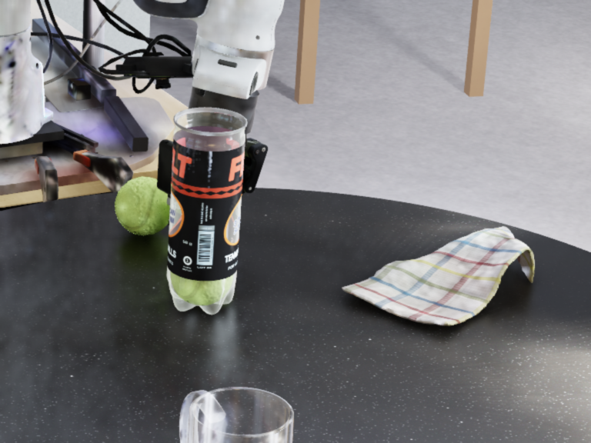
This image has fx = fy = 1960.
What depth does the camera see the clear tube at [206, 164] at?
roughly 2.03 meters
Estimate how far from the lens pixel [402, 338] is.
roughly 2.08 meters
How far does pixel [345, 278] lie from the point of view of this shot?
roughly 2.21 meters
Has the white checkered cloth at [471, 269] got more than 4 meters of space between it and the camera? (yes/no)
no
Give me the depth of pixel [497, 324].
roughly 2.13 meters
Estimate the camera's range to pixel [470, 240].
roughly 2.25 meters
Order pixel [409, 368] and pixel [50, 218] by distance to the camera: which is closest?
pixel [409, 368]
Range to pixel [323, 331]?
roughly 2.09 meters
